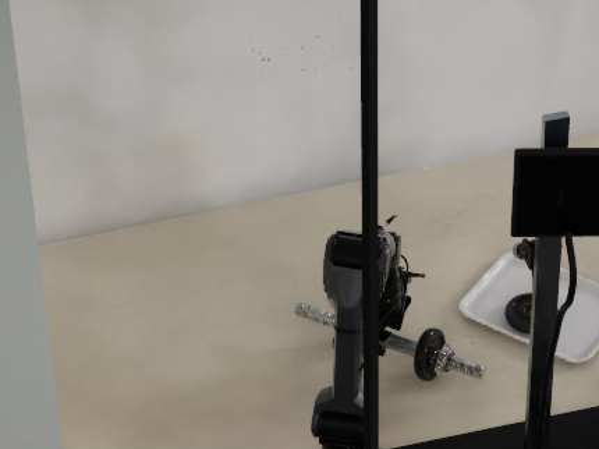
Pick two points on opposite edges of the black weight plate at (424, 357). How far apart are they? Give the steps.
True size ≈ 9.2 cm
Edges: (421, 380), (435, 327)
Size in the image = √((435 - 421)² + (380 - 327)²) = 55 px
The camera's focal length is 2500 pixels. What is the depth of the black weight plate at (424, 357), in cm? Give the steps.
Depth = focal length · true size / size in the image = 2500 · 9.2 / 55 = 418.2 cm
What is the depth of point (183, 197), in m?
4.542
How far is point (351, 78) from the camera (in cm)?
449.0
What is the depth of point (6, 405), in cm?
347.7
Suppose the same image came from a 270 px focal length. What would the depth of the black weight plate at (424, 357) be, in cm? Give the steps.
Depth = focal length · true size / size in the image = 270 · 9.2 / 55 = 45.2 cm
